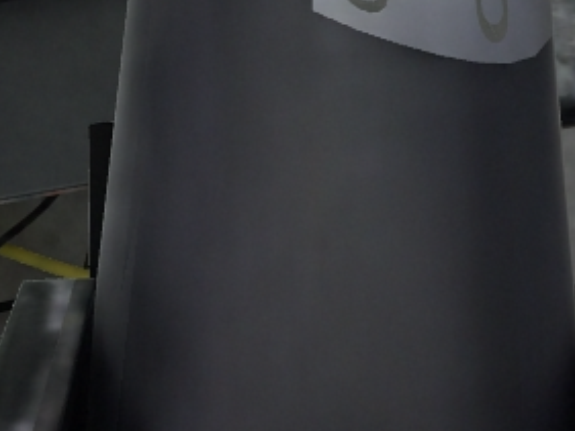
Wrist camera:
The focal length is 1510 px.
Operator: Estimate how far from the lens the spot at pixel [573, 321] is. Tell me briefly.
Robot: Somewhere near 13.1 cm.
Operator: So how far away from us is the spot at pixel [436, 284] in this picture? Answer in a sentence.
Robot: It's roughly 12.2 cm from the lens.
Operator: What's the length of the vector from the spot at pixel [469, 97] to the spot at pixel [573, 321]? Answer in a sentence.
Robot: I'd say 2.2 cm.
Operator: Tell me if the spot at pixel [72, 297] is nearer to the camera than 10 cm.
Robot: no
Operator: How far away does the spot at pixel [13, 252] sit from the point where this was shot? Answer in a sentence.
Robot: The depth is 110.3 cm.
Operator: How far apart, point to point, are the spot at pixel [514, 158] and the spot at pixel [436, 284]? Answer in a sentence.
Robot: My estimate is 1.3 cm.
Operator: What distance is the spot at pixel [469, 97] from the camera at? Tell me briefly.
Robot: Roughly 12.5 cm.
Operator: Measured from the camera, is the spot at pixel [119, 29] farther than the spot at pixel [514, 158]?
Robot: yes
